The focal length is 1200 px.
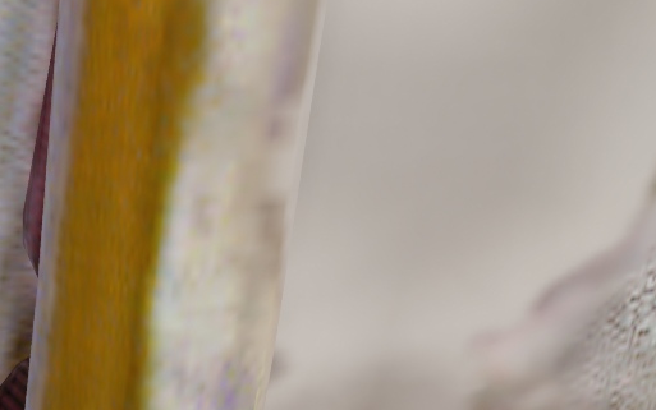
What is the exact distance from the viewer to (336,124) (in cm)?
19.9

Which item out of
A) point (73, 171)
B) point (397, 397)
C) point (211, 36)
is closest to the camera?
point (211, 36)

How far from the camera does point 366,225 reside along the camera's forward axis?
212 millimetres

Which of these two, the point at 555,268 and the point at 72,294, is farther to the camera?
the point at 555,268

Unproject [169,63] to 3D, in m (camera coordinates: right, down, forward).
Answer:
(-0.020, -0.018, 0.148)

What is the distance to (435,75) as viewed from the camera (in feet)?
0.69

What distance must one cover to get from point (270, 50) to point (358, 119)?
5.1 centimetres

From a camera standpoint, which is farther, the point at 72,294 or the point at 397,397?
the point at 397,397

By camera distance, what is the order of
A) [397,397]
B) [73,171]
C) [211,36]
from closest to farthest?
[211,36], [73,171], [397,397]

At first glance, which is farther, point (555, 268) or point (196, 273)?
point (555, 268)

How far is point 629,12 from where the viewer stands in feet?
0.77

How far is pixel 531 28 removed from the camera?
22.0 cm

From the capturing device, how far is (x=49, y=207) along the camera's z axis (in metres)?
0.18

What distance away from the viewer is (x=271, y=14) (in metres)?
0.15

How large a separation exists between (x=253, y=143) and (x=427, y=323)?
85 mm

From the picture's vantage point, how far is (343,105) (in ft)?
0.65

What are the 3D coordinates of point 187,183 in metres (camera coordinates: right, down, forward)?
(-0.018, -0.003, 0.153)

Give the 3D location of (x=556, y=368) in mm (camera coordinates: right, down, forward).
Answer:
(49, 35, 263)

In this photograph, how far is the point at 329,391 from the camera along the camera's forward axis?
0.22 meters

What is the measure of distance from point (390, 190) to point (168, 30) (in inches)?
2.93

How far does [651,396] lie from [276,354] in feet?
0.39

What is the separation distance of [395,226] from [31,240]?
0.07 m

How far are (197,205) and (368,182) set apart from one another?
0.193 feet
